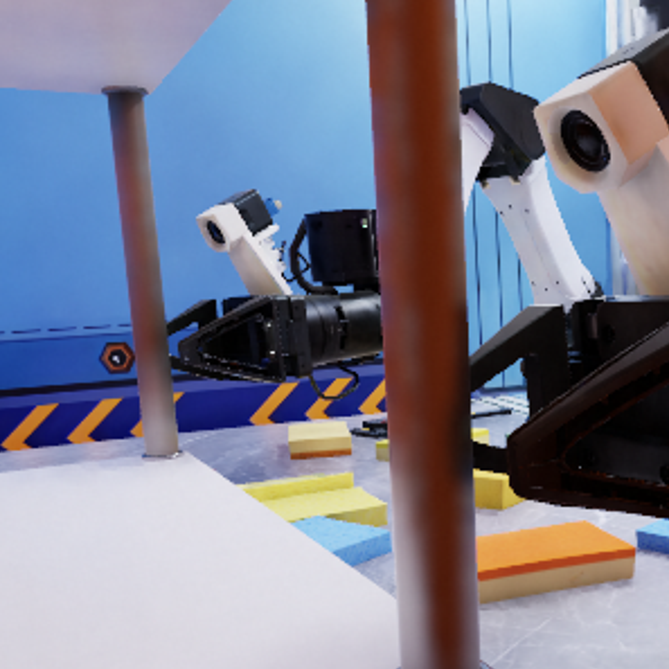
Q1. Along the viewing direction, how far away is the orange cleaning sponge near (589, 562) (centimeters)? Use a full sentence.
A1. From the lens, the orange cleaning sponge near (589, 562) is about 50.3 centimetres away.

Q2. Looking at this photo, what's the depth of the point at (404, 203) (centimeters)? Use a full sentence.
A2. The camera is separated from the point at (404, 203) by 23.9 centimetres.

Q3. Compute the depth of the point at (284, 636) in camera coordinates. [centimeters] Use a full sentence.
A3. From the viewpoint of this photo, the point at (284, 636) is 30.6 centimetres away.

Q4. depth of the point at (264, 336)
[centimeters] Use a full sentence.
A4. Measured from the camera, the point at (264, 336) is 69.4 centimetres away.

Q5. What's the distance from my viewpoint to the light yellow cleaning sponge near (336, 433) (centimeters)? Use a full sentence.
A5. The camera depth at the light yellow cleaning sponge near (336, 433) is 100.0 centimetres.

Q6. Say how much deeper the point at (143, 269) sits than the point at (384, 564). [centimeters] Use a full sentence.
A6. The depth of the point at (143, 269) minus the depth of the point at (384, 564) comes out to 8.9 centimetres.

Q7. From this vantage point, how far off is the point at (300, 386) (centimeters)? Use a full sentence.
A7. The point at (300, 386) has a depth from the camera of 134.1 centimetres.

